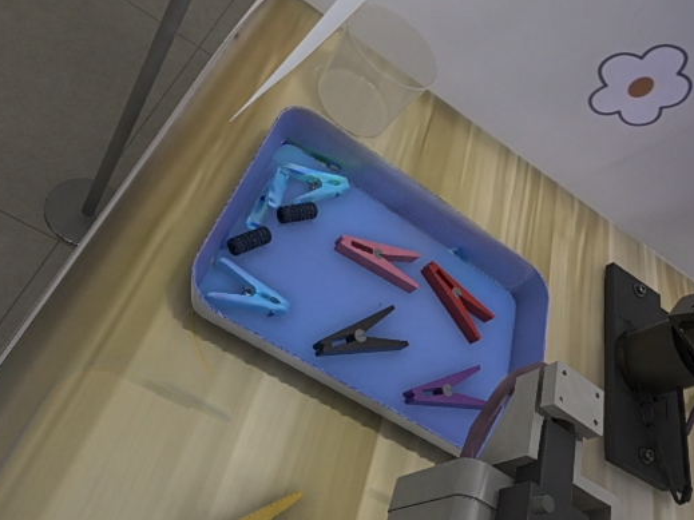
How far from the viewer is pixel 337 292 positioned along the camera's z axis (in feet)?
1.478

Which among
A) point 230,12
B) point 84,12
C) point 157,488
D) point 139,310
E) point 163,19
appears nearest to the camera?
point 157,488

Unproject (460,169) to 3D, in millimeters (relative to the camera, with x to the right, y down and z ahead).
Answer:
(111, -88, 586)

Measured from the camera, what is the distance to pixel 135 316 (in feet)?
1.228

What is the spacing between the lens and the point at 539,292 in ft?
1.720

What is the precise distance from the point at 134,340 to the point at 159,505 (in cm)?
9.1

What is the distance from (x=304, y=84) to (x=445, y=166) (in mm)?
152

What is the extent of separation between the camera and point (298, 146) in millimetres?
487

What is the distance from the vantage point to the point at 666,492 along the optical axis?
0.547 metres

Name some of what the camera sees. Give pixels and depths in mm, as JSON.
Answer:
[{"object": "purple peg", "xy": [445, 396], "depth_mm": 446}, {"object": "red peg", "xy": [444, 281], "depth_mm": 499}, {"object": "blue clip", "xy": [258, 292], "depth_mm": 406}, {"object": "pink peg", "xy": [359, 249], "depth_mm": 461}, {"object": "clear container", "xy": [349, 82], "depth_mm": 487}]

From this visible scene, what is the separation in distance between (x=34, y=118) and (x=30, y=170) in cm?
11.4

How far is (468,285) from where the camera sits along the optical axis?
0.522 m

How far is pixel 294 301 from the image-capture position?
42.9 centimetres

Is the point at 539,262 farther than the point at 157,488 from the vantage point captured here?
Yes

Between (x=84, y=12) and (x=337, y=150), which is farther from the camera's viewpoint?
(x=84, y=12)

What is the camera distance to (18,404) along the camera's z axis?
0.327 metres

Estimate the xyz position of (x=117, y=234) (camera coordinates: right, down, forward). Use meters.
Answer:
(-0.139, -0.016, 0.389)

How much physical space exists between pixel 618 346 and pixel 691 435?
5.21 inches
